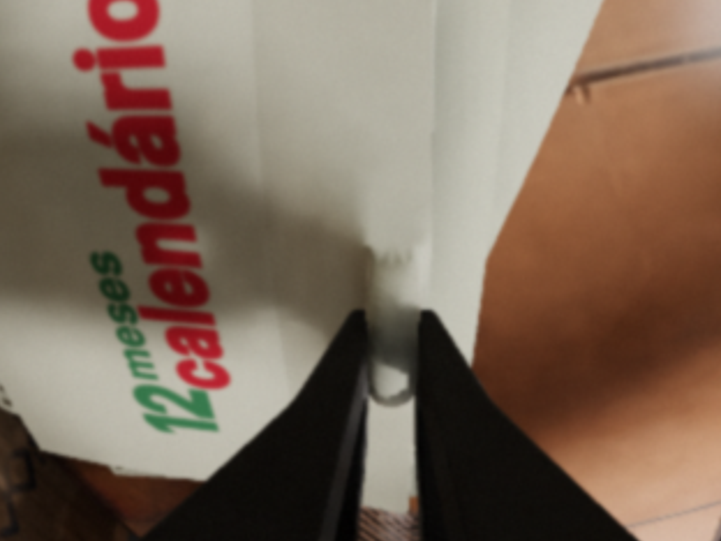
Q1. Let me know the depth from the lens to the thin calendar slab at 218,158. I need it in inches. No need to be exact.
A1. about 5 in

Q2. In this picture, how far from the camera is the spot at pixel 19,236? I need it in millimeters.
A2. about 136 mm

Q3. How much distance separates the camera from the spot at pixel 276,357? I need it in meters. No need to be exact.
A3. about 0.15 m

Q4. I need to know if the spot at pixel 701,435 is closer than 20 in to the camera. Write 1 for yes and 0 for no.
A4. 1

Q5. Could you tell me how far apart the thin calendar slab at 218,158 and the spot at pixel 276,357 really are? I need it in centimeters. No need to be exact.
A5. about 6 cm

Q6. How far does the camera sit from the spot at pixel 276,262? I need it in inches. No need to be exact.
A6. about 5 in

